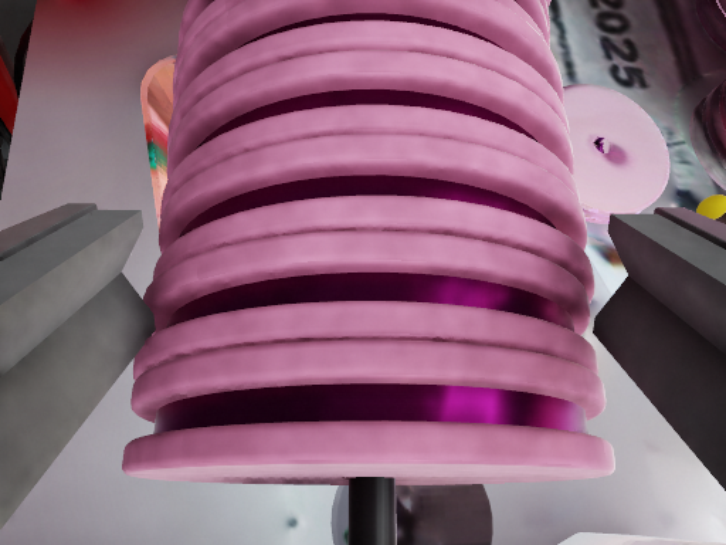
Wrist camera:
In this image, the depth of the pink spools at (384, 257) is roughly 83 mm.
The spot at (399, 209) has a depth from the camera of 86 mm.
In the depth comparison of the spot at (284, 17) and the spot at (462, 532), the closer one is the spot at (284, 17).
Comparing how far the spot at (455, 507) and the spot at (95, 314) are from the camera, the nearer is the spot at (95, 314).
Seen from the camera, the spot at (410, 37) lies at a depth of 97 mm.
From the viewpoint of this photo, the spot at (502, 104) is 102 mm away.
